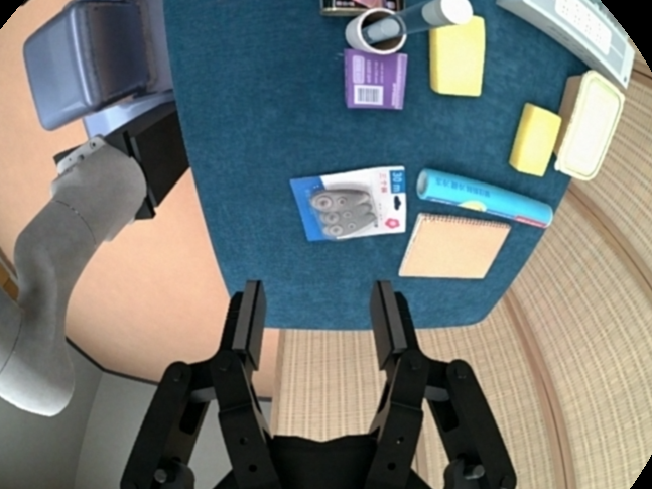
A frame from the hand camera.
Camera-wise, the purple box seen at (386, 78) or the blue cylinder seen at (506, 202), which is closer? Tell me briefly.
That would be the purple box.
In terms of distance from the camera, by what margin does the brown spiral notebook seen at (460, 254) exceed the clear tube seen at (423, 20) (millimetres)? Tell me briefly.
The brown spiral notebook seen at (460, 254) is farther by 373 millimetres.
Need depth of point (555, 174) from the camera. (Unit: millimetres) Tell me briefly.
Around 372 millimetres.
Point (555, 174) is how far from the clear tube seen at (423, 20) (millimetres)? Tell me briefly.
Just about 453 millimetres.
